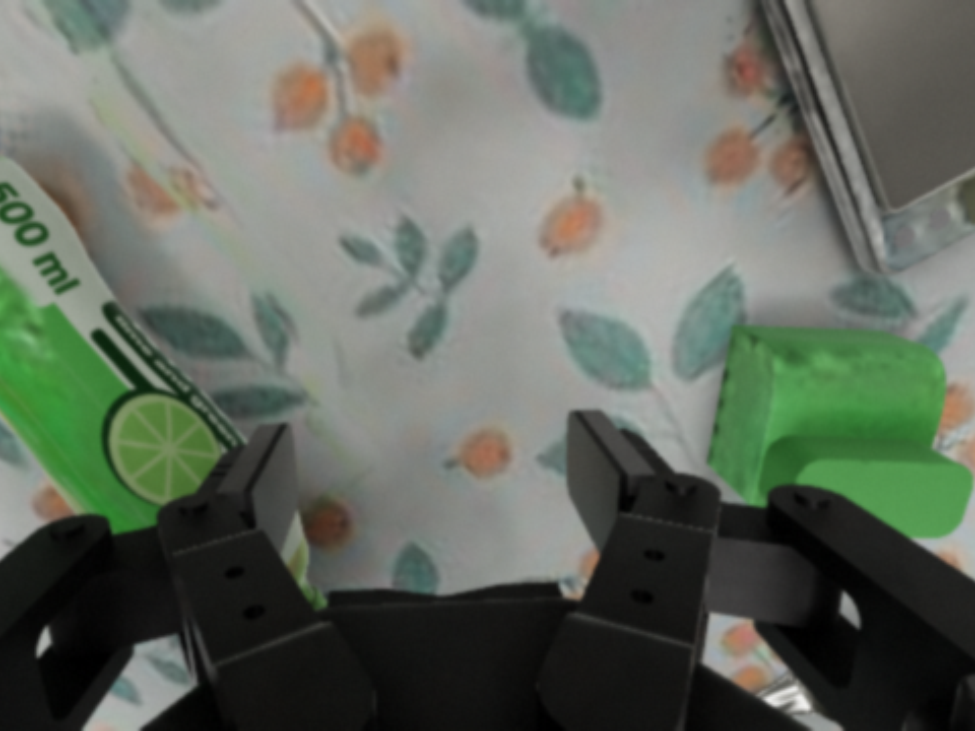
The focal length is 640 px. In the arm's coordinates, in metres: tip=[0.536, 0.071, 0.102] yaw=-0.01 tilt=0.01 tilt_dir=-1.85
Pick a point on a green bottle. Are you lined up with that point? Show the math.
Green bottle: at (45, 309)
Where the gripper would land: (423, 339)
Gap right in the image ≈ -0.119 m
Gap up in the image ≈ 0.028 m
Image right, in the arm's axes = (cos(yaw), sin(yaw)) = (cos(-0.01), sin(-0.01)) = (1.000, -0.010)
Image up, in the arm's axes = (-sin(yaw), cos(yaw)) = (0.010, 1.000)
Move = gap right * image right + gap up * image up = -0.119 * (1.000, -0.010) + 0.028 * (0.010, 1.000) = (-0.119, 0.029) m
New position = tip + move = (0.536, 0.071) + (-0.119, 0.029) = (0.417, 0.100) m
Distance to move = sqrt((-0.119)^2 + 0.029^2) = 0.122 m
Lined up (within 0.02 m)? 0.122 >= 0.02, so no
